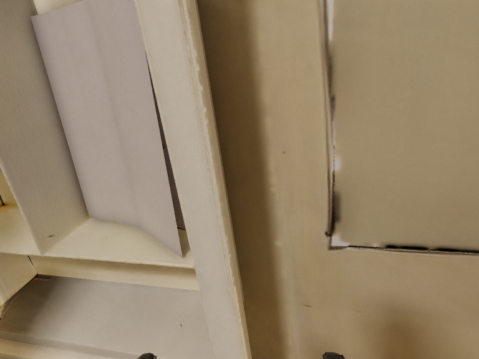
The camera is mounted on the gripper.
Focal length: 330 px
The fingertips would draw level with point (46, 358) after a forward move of 18.8 cm.
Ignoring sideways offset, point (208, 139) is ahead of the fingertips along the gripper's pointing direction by 11.2 cm.
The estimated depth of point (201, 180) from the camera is 18.8 cm.
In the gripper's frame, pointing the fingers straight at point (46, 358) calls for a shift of 20.8 cm left and 23.0 cm down.
